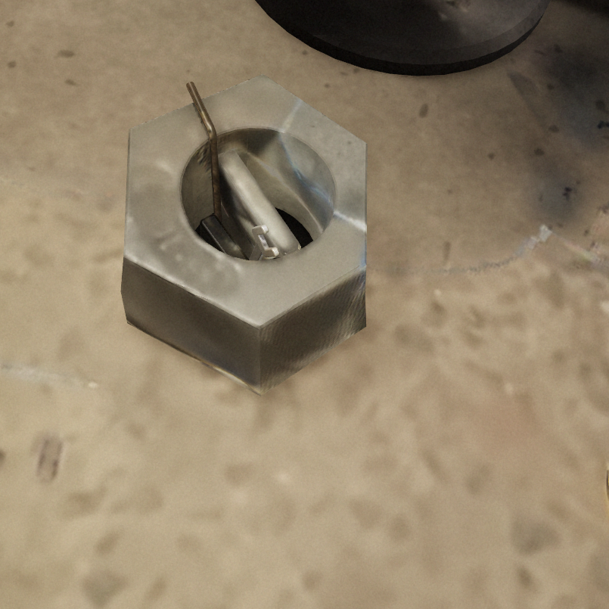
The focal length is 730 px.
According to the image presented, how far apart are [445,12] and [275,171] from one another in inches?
9.19

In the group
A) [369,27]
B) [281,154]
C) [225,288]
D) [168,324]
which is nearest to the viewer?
[225,288]

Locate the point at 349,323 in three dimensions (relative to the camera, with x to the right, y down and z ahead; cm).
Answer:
(2.9, 1.2, 47.8)

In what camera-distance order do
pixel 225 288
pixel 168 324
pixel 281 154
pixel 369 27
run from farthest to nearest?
pixel 369 27 → pixel 281 154 → pixel 168 324 → pixel 225 288

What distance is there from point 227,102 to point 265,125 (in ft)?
0.094

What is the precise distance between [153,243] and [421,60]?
0.301 m

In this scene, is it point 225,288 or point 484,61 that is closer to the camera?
point 225,288

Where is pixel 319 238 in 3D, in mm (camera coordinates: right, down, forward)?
(9, -38, 426)

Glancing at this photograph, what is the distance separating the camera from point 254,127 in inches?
17.82

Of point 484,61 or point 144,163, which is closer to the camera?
point 144,163

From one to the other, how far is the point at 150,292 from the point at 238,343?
0.192ft

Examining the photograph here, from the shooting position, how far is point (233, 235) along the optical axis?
51.0cm

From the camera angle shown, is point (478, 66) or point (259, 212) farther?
point (478, 66)

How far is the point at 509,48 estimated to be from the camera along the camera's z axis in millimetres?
616

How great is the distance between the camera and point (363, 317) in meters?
0.490

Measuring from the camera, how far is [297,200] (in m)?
0.512

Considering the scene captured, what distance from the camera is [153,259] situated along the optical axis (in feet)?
1.341

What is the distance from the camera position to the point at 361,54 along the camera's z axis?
1.923ft

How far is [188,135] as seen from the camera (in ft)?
1.455

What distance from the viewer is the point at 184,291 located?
407mm

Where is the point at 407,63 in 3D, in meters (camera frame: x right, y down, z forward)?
(0.084, -0.197, 0.588)

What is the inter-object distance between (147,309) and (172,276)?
0.045m

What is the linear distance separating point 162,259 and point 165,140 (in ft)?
0.263
